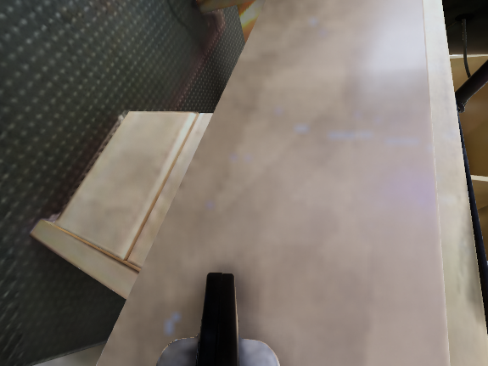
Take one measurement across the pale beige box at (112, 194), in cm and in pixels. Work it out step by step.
True size: about 39.3 cm
Opposite edges: (89, 242), (155, 111)
Size in pixels = sqrt((155 - 89)^2 + (242 - 111)^2) = 147 px
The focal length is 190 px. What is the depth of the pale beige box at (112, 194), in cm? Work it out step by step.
Depth = focal length * true size / size in pixels = 190 * 39.3 / 147 = 50.8 cm
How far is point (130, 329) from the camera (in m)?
0.101
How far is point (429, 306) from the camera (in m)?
0.071
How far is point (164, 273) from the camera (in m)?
0.110
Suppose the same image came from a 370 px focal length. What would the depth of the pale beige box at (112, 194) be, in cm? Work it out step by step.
Depth = focal length * true size / size in pixels = 370 * 39.3 / 147 = 98.9 cm
